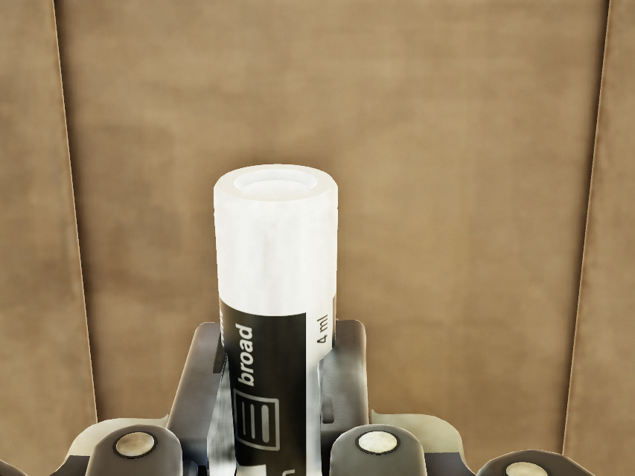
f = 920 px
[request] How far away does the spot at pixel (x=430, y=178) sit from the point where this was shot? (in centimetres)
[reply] From the viewpoint of this photo, the spot at pixel (x=430, y=178) is 18.0 cm away.
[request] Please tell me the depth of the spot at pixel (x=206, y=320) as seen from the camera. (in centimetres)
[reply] The z-distance from the camera to the spot at pixel (x=206, y=320) is 18.9 cm.
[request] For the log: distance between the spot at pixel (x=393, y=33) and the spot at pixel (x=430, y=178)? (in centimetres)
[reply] The segment joining the spot at pixel (x=393, y=33) and the spot at pixel (x=430, y=178) has a length of 2.9 cm.
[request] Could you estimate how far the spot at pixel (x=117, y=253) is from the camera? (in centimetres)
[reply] The z-distance from the camera to the spot at pixel (x=117, y=253) is 18.3 cm.
